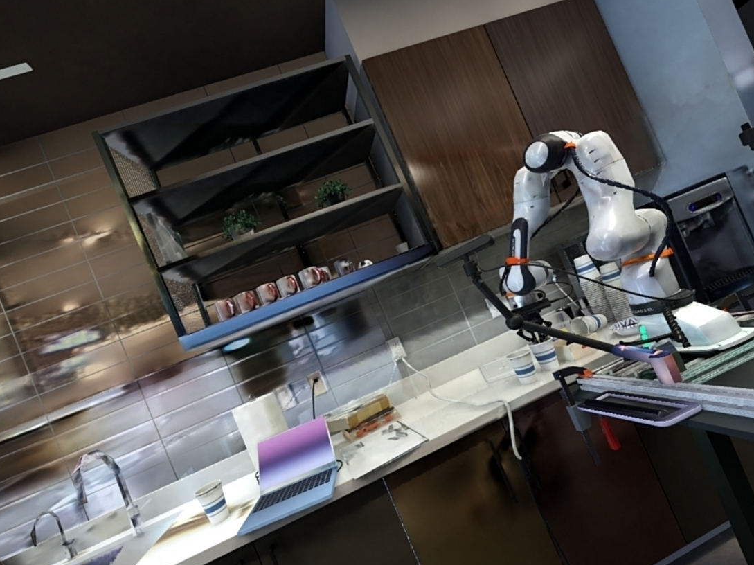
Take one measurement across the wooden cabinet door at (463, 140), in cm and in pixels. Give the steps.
Real span ≈ 89.6 cm
Endpoints: (421, 42), (500, 226)
Span in pixels = sqrt((500 - 421)^2 + (226 - 42)^2) = 200 px
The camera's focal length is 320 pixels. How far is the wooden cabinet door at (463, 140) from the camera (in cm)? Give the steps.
Distance = focal length * real span / span in pixels = 320 * 89.6 / 200 = 143.4 cm
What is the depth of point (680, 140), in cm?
145.8
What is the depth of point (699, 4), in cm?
124.9
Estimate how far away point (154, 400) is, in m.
1.53
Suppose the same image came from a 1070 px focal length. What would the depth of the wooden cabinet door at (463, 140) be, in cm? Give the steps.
Distance = focal length * real span / span in pixels = 1070 * 89.6 / 200 = 479.4 cm
